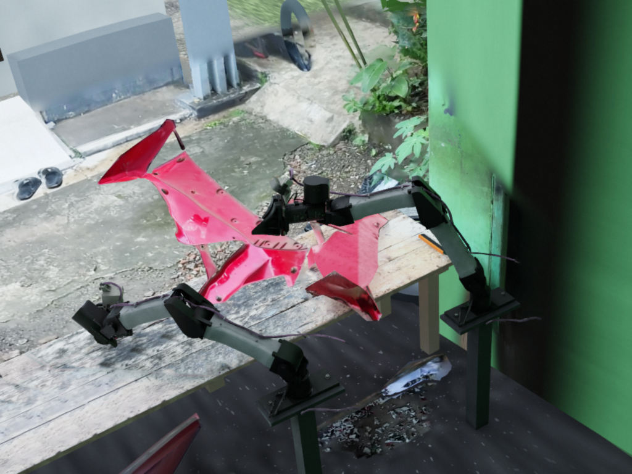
<question>Need depth of the large red fairing panel at column 192, row 194 from the camera.</question>
<answer>2.20 m</answer>
<question>What distance separates the spot at column 269, row 242 from the camera?</question>
<answer>2.32 m</answer>
<question>How far is the large red fairing panel at column 192, row 194 to the red plastic fairing at column 345, row 276?</question>
<answer>0.61 m</answer>
<question>I need to know which of the red plastic fairing at column 345, row 276 and the spot at column 128, row 324 is farther from the camera.</question>
<answer>the red plastic fairing at column 345, row 276</answer>
<question>At what distance from the camera does the spot at column 232, row 285 appear?</question>
<answer>2.38 m</answer>
